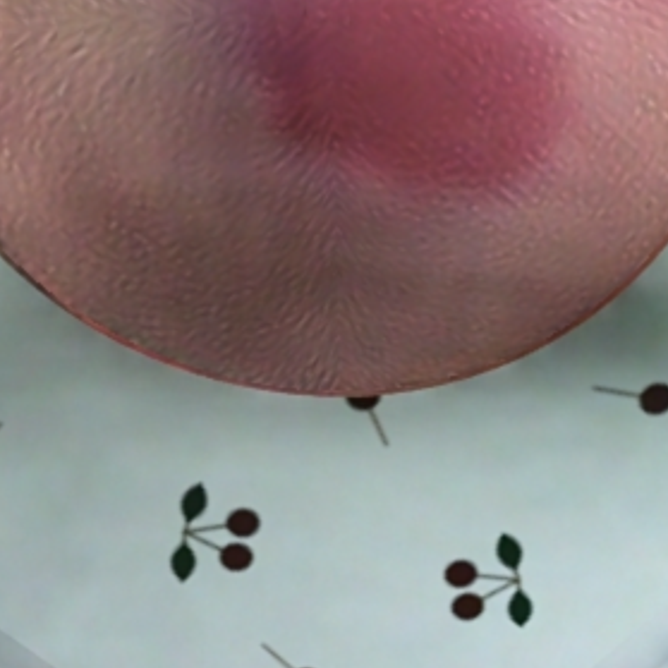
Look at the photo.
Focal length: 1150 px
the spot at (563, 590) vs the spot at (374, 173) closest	The spot at (374, 173).
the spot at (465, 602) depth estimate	14.5 centimeters.
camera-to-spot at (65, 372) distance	12.7 centimeters.
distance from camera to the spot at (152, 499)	13.5 centimeters.
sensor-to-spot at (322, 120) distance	11.3 centimeters.
